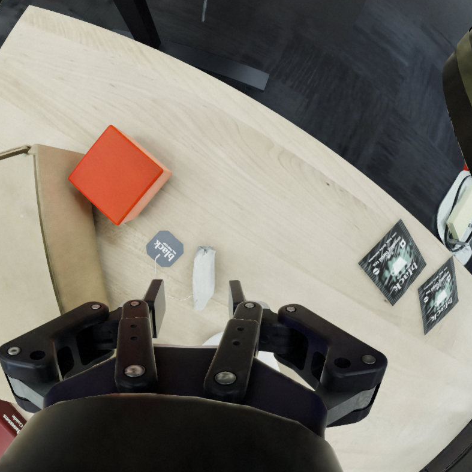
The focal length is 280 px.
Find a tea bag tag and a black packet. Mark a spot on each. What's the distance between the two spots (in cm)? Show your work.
Tea bag tag: pixel (164, 248), depth ≈ 23.7 cm
Black packet: pixel (444, 288), depth ≈ 24.0 cm
Difference in the image plane ≈ 32.8 cm
Depth difference = 24.0 - 23.7 = 0.3 cm
Straight-line distance = √(difference in the image plane² + depth difference²) = √(32.8² + 0.3²) = 32.8 cm
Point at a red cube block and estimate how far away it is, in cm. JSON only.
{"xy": [114, 155], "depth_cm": 17.8}
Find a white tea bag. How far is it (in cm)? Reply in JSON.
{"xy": [207, 256], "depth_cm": 20.9}
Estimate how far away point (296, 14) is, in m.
1.010
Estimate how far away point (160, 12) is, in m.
1.013
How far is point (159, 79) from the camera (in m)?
0.222
